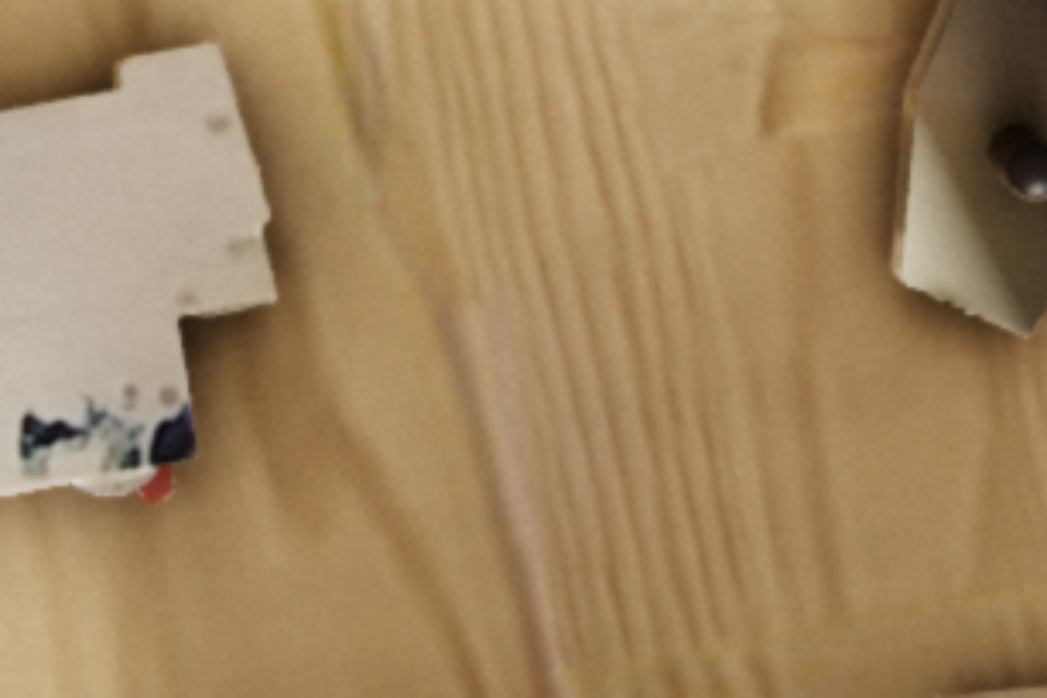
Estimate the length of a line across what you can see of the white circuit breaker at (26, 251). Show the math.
Physical size ~ 5.9 cm
Edges: (4, 109), (62, 481)
Size in pixels = sqrt((62 - 4)**2 + (481 - 109)**2) = 376 px
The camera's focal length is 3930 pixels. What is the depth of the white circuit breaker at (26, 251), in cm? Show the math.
Depth = focal length * physical size / size in pixels = 3930 * 5.9 / 376 = 61.7 cm
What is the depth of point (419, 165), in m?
0.644
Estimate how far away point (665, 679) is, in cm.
63.9
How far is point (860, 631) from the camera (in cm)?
64.0
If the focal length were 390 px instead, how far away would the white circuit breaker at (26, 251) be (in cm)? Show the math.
Depth = focal length * physical size / size in pixels = 390 * 5.9 / 376 = 6.1 cm
